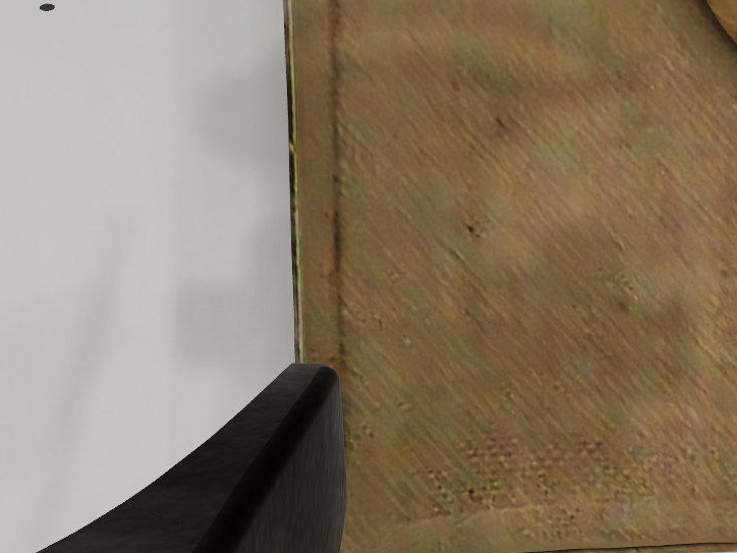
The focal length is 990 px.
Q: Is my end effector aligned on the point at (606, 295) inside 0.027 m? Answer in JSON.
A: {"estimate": false}
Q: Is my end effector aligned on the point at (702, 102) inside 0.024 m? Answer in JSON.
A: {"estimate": false}
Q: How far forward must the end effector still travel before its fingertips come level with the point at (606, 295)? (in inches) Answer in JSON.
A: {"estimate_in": 6.1}
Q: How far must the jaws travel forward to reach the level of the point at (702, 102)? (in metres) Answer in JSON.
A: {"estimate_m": 0.176}
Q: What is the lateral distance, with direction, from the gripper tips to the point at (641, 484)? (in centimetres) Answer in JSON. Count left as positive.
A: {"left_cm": -3.4}
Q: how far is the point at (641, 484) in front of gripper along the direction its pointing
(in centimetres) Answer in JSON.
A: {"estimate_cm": 13.2}
